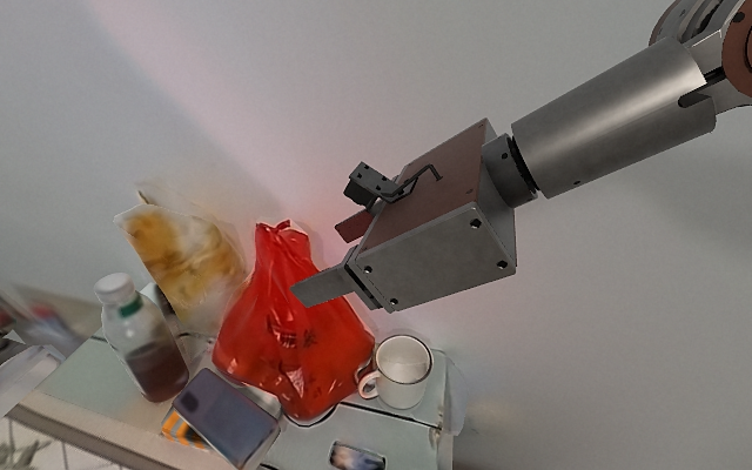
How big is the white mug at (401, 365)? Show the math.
Real size ≈ 13.0 cm
Edge pixels: (381, 407), (416, 337)
Size in pixels = sqrt((416 - 381)^2 + (407 - 337)^2) = 78 px
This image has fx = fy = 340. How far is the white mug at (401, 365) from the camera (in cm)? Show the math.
Distance = focal length * real size / size in pixels = 340 * 13.0 / 78 = 56.7 cm
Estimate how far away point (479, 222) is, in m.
0.162
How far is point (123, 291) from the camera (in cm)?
45.8
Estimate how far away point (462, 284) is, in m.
0.186
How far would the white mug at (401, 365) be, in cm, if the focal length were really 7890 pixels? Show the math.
Distance = focal length * real size / size in pixels = 7890 * 13.0 / 78 = 1315.0 cm
